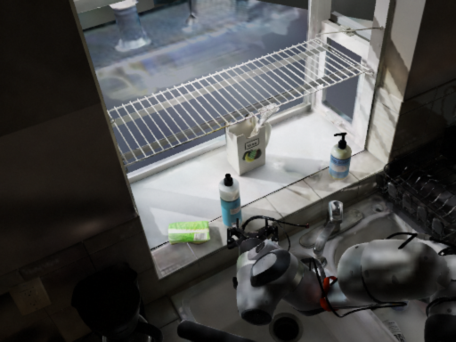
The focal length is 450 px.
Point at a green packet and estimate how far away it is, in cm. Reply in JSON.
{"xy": [196, 232], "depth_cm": 138.7}
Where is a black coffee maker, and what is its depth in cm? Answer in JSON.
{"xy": [111, 314], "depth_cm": 103.2}
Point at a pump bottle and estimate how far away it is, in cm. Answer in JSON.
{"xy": [344, 158], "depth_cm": 146.0}
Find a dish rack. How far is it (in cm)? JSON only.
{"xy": [422, 151], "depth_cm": 160.0}
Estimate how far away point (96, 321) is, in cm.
102.3
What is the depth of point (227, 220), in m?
1.378
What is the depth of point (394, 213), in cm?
150.1
